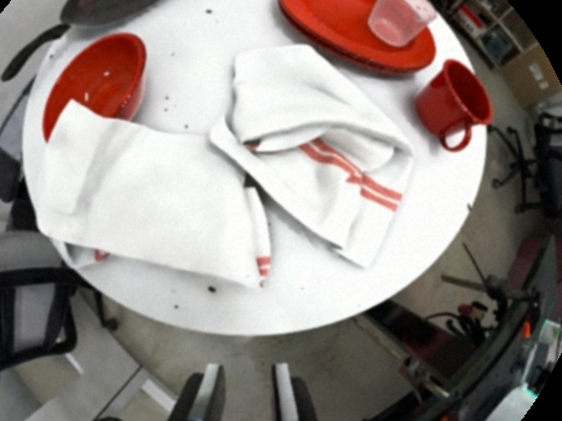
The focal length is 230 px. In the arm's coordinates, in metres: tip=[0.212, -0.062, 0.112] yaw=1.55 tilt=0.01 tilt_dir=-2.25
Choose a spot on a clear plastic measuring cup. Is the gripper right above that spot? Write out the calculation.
Clear plastic measuring cup: pixel (397, 28)
Going straight down, the gripper lands at: (255, 290)
Error right in the image ~ 0.187 m
Error up in the image ~ 0.326 m
Image right, in the arm's axes = (cos(yaw), sin(yaw)) = (cos(1.55), sin(1.55)) = (0.021, 1.000)
Image up, in the arm's axes = (-sin(yaw), cos(yaw)) = (-1.000, 0.021)
Move = error right * image right + error up * image up = 0.187 * (0.021, 1.000) + 0.326 * (-1.000, 0.021) = (-0.322, 0.194) m
Goal = tip + move = (0.212, -0.062) + (-0.322, 0.194) = (-0.110, 0.132) m
Distance to move = sqrt((-0.322)**2 + 0.194**2) = 0.376 m
Lined up (within 0.02 m)? 0.376 >= 0.02, so no
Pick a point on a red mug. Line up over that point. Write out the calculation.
Red mug: pixel (445, 98)
Going straight down, the gripper lands at: (255, 290)
Error right in the image ~ 0.216 m
Error up in the image ~ 0.211 m
Image right, in the arm's axes = (cos(yaw), sin(yaw)) = (cos(1.55), sin(1.55)) = (0.021, 1.000)
Image up, in the arm's axes = (-sin(yaw), cos(yaw)) = (-1.000, 0.021)
Move = error right * image right + error up * image up = 0.216 * (0.021, 1.000) + 0.211 * (-1.000, 0.021) = (-0.206, 0.220) m
Goal = tip + move = (0.212, -0.062) + (-0.206, 0.220) = (0.006, 0.158) m
Distance to move = sqrt((-0.206)**2 + 0.220**2) = 0.301 m
Lined up before moving (within 0.02 m)? 0.301 >= 0.02, so no
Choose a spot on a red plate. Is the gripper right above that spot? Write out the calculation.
Red plate: pixel (340, 15)
Going straight down, the gripper lands at: (255, 290)
Error right in the image ~ 0.125 m
Error up in the image ~ 0.380 m
Image right, in the arm's axes = (cos(yaw), sin(yaw)) = (cos(1.55), sin(1.55)) = (0.021, 1.000)
Image up, in the arm's axes = (-sin(yaw), cos(yaw)) = (-1.000, 0.021)
Move = error right * image right + error up * image up = 0.125 * (0.021, 1.000) + 0.380 * (-1.000, 0.021) = (-0.377, 0.133) m
Goal = tip + move = (0.212, -0.062) + (-0.377, 0.133) = (-0.165, 0.071) m
Distance to move = sqrt((-0.377)**2 + 0.133**2) = 0.400 m
Lined up (within 0.02 m)? 0.400 >= 0.02, so no
